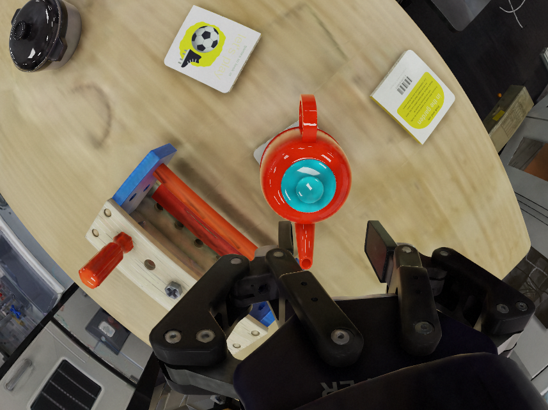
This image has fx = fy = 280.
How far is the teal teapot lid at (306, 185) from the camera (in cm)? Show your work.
Physical size ≈ 5.6 cm
Edges: (280, 185), (336, 185)
Size in pixels = 336 - 280 = 56 px
Depth = focal length * physical size / size in pixels = 280 * 5.6 / 56 = 28.0 cm
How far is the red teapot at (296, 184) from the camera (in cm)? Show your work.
Physical size ≈ 9.6 cm
Edges: (266, 201), (347, 158)
Size in pixels = sqrt((347 - 266)^2 + (201 - 158)^2) = 92 px
Depth = focal length * physical size / size in pixels = 280 * 9.6 / 92 = 29.2 cm
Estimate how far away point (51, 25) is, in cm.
25.6
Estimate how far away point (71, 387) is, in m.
0.410
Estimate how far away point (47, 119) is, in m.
0.366
